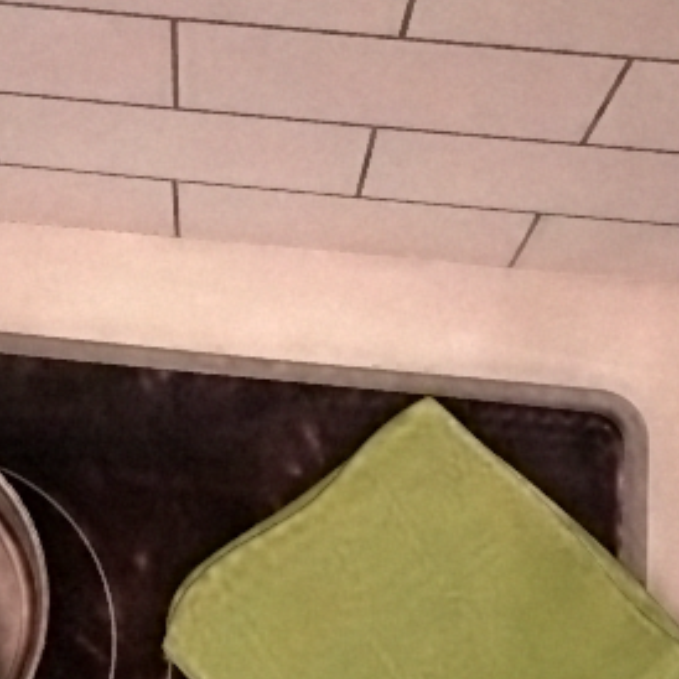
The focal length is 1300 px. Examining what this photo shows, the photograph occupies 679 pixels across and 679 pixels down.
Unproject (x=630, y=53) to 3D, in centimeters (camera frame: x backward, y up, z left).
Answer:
(-29.5, 6.0, -6.1)

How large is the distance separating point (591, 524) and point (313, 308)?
0.325ft

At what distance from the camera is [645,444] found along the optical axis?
1.243 feet

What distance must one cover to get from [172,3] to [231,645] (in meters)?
0.16

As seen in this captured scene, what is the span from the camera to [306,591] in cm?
34.5

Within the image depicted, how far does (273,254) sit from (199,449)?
6.6cm

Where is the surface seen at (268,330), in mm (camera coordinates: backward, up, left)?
(-382, 2, 21)

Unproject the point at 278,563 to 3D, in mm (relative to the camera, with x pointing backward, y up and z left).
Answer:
(-346, -60, 16)

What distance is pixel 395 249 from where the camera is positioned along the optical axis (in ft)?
1.28

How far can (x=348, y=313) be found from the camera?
15.23 inches

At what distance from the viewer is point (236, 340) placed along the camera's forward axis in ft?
1.25

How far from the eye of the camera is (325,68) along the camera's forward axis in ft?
1.00

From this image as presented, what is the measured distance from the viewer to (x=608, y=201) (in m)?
0.36

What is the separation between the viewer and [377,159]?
1.121 feet

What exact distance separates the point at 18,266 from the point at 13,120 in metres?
0.06

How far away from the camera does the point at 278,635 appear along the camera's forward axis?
340mm
